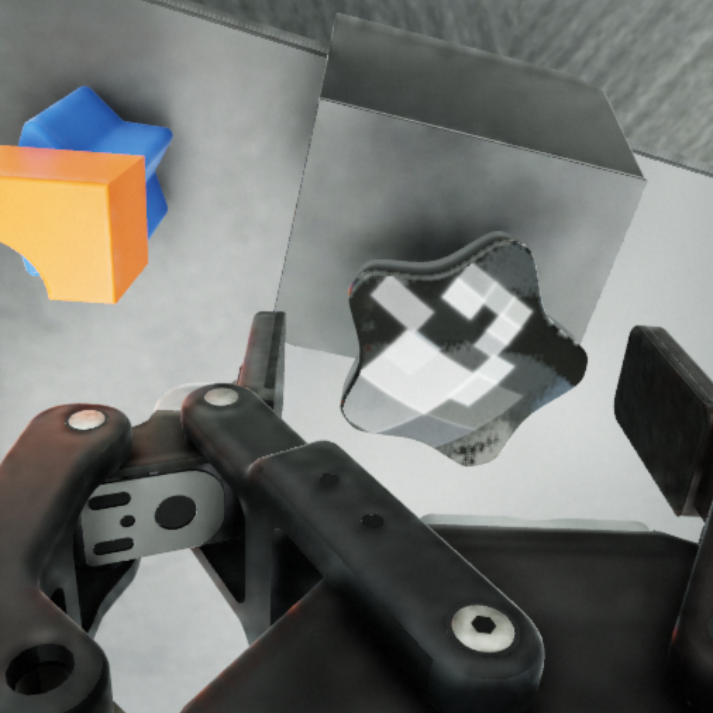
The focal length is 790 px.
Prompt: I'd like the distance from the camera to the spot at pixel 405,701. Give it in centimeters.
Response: 7.4 cm

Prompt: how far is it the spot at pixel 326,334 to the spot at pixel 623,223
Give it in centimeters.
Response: 7.6 cm

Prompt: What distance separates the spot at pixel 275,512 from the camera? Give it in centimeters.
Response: 9.4 cm

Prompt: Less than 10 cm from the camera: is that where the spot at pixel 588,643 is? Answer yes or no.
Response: Yes

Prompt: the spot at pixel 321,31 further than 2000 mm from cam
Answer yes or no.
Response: No

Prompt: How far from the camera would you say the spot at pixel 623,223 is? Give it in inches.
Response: 7.4 in

